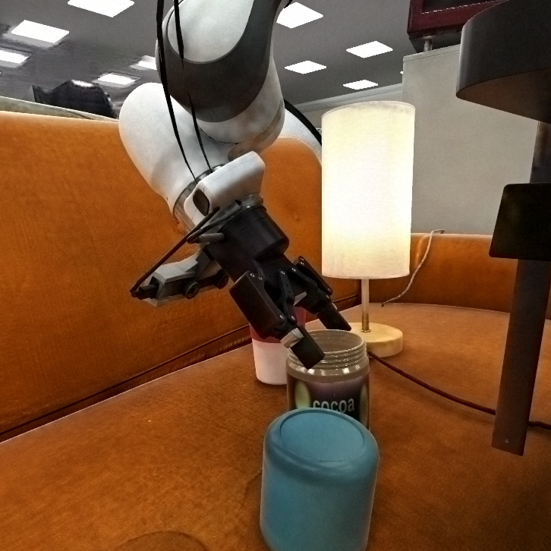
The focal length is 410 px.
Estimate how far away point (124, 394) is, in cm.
60.6
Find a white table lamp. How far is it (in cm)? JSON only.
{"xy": [374, 190], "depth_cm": 59.4}
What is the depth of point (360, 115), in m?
0.58
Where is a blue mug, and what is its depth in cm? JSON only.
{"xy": [328, 476], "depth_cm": 26.2}
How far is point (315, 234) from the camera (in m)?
1.02
